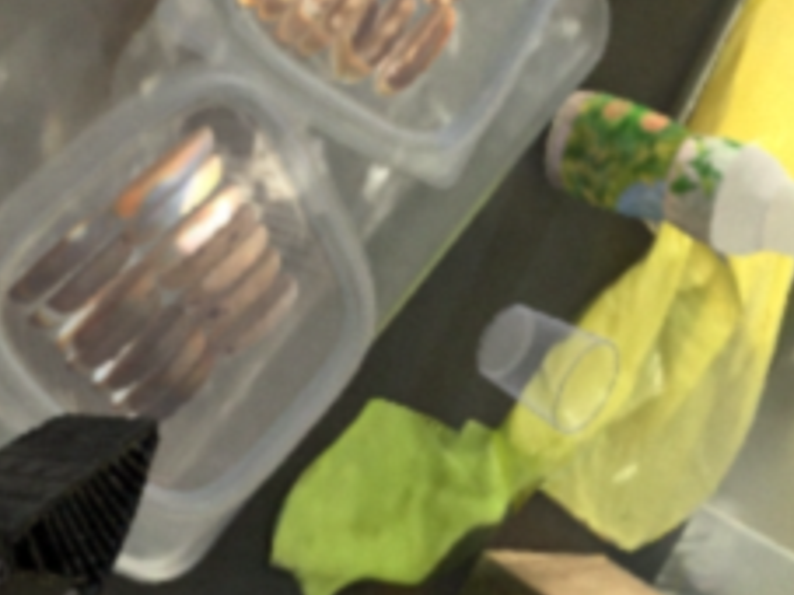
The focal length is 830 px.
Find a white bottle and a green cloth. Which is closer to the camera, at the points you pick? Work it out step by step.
White bottle: at (659, 152), depth ≈ 53.3 cm
Green cloth: at (435, 484), depth ≈ 59.9 cm
Depths: 53.3 < 59.9
Closer: white bottle
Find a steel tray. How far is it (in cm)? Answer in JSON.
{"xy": [736, 1], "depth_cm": 69.4}
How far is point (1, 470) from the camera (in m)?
0.136
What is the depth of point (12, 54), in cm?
21.8
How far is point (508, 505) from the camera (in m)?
0.703
